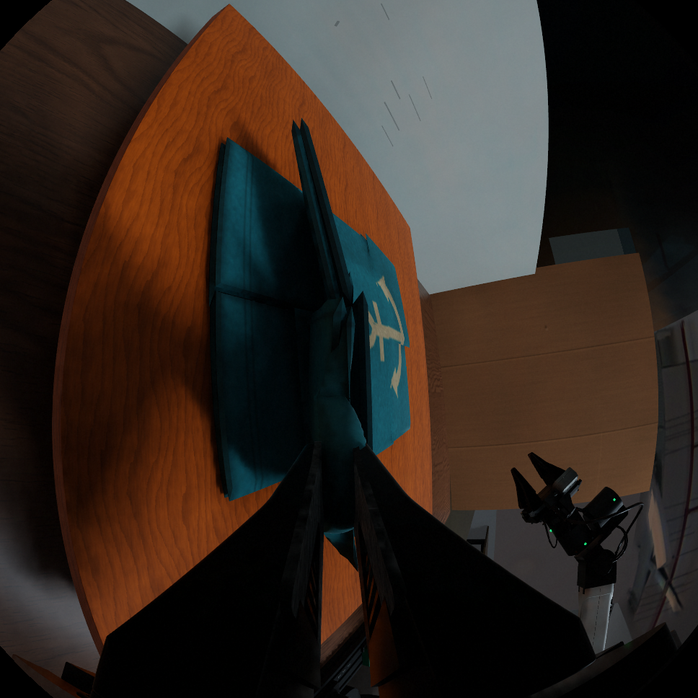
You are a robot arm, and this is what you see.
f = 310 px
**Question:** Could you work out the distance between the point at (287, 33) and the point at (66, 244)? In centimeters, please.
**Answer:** Approx. 31.0 centimeters

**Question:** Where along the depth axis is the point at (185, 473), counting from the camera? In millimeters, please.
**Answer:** Approx. 99 millimeters

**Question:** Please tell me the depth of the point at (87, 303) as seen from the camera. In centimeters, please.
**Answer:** Approx. 7.4 centimeters

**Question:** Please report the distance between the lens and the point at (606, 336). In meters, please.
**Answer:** Approx. 0.784 meters

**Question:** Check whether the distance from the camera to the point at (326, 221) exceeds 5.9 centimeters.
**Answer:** Yes

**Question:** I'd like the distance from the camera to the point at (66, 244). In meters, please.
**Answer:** Approx. 0.126 meters

